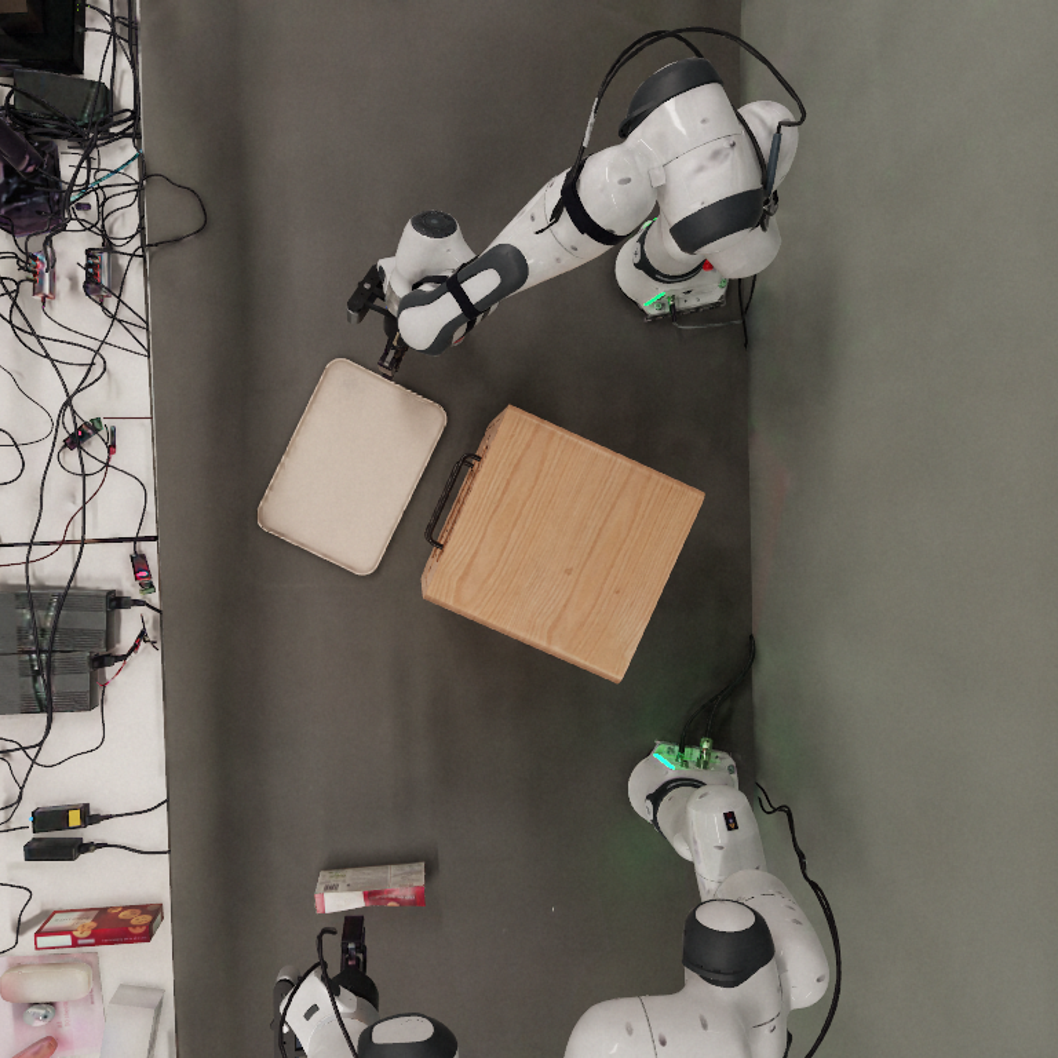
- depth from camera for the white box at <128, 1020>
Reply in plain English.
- Around 1.55 m.
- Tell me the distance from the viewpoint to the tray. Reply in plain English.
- Around 1.56 m.
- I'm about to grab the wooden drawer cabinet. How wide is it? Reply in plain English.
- Looks like 0.39 m.
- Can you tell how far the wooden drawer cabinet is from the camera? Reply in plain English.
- 1.24 m.
